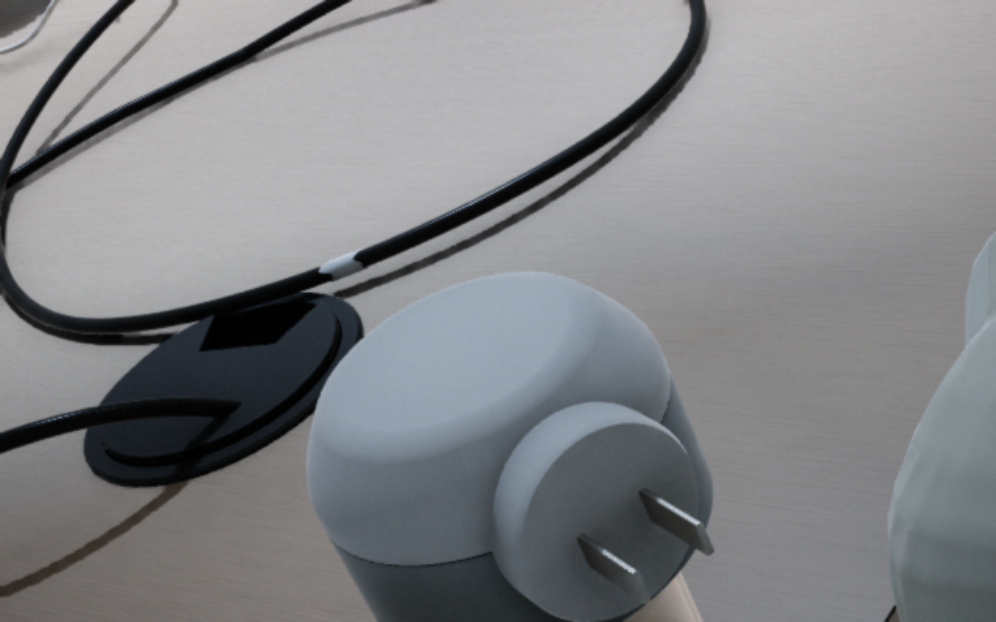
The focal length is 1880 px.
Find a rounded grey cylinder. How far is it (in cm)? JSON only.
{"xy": [444, 467], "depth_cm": 29.8}
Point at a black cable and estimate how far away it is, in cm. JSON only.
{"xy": [554, 168], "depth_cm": 54.6}
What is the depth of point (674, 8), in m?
0.63
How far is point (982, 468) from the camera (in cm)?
24.6
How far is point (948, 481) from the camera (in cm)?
25.0
